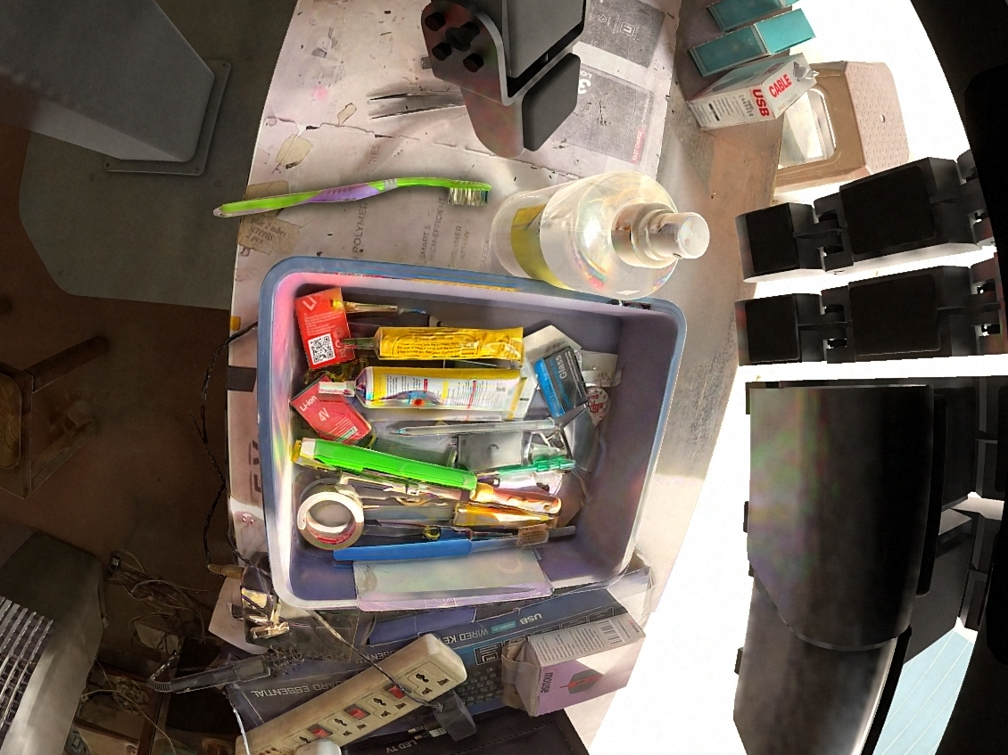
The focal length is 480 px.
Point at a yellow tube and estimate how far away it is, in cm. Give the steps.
Pixel: (427, 347)
Opposite edges: (343, 344), (521, 344)
Apparent span = 521 - 343 = 178 px
Actual span ≈ 12.6 cm
Depth = focal length * actual span / apparent span = 480 * 12.6 / 178 = 34.0 cm
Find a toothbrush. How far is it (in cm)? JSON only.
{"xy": [477, 198], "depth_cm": 32.0}
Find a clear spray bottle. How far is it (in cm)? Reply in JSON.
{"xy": [582, 242], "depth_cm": 22.2}
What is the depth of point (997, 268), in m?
0.07
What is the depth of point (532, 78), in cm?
9.2
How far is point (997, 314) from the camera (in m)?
0.08
